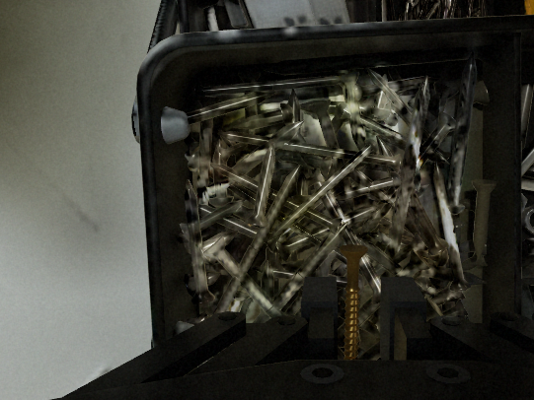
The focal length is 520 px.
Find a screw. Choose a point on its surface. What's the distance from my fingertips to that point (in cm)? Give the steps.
Where the fingertips would meet: at (358, 312), depth ≈ 11.8 cm
Screw: at (480, 238), depth ≈ 12.1 cm
Ahead = object depth − fingertip depth = 12.1 − 11.8 = 0.3 cm
Right of the fingertips ≈ 2.9 cm
Down from the fingertips ≈ -1.6 cm
Distance = √(ahead² + right² + down²) = √(0.3² + 2.9² + (-1.6)²) = 3.3 cm
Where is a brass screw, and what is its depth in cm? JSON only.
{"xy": [352, 303], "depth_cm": 12.1}
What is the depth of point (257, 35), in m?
0.106
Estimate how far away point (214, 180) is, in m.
0.126
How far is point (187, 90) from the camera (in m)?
0.131
